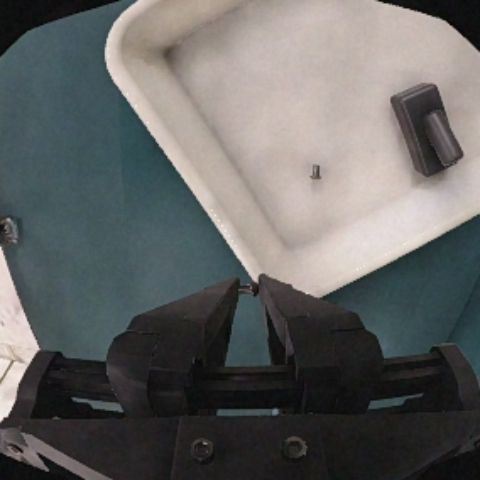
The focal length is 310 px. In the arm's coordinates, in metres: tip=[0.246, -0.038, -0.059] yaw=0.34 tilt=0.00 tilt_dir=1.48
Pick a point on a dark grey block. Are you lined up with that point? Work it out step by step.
Dark grey block: at (425, 100)
Where the gripper would land: (247, 253)
Gap right in the image ≈ 0.118 m
Gap up in the image ≈ 0.105 m
Image right, in the arm's axes = (cos(yaw), sin(yaw)) = (cos(0.34), sin(0.34)) = (0.943, 0.333)
Image up, in the arm's axes = (-sin(yaw), cos(yaw)) = (-0.333, 0.943)
Move = gap right × image right + gap up × image up = 0.118 × (0.943, 0.333) + 0.105 × (-0.333, 0.943) = (0.076, 0.138) m
Goal = tip + move = (0.246, -0.038) + (0.076, 0.138) = (0.322, 0.100) m
Distance to move = √(0.076² + 0.138²) = 0.158 m
Lined up (within 0.02 m)? 0.158 ≥ 0.02, so no
